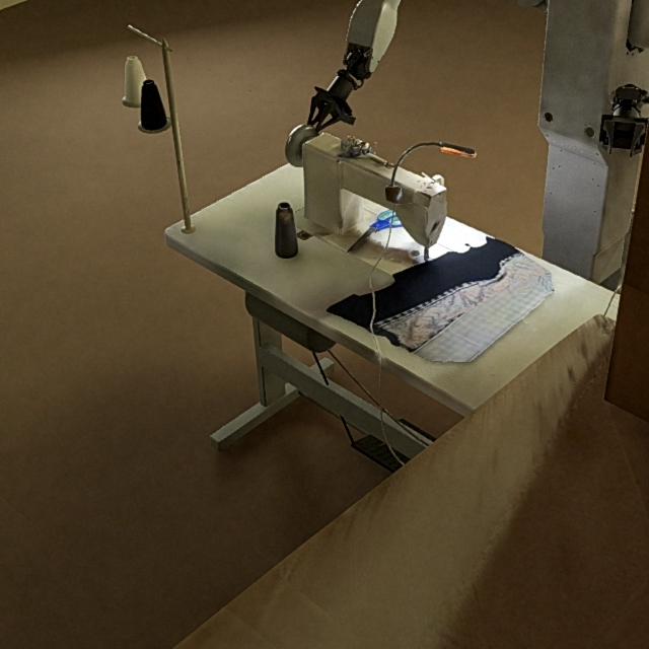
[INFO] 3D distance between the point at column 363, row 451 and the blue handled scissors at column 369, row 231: 0.70 m
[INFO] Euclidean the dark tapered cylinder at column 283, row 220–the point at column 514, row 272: 0.59 m
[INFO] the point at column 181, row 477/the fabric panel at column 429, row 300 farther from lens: The point at column 181, row 477
